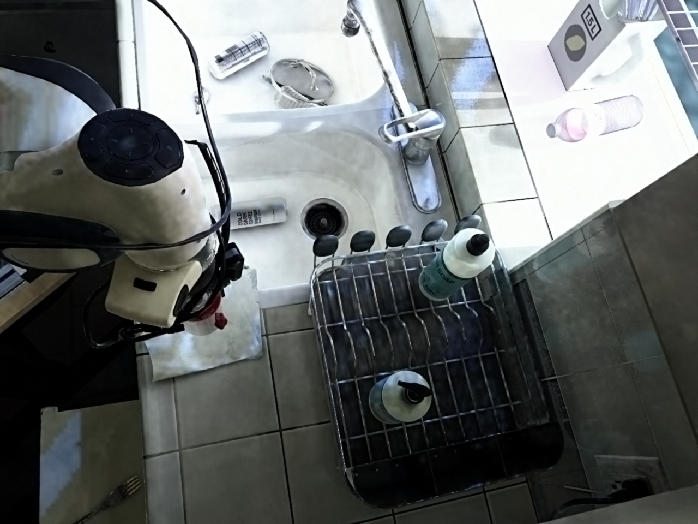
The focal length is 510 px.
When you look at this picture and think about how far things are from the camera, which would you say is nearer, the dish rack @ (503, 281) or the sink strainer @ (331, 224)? the dish rack
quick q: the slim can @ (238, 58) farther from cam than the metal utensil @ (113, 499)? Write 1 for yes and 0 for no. 1
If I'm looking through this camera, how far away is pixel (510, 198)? 894 mm
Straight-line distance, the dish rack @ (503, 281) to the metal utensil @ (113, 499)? 726 mm
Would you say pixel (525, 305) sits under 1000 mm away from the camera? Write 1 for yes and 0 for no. 1
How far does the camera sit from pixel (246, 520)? 748 mm
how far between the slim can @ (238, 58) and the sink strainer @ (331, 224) 480 mm
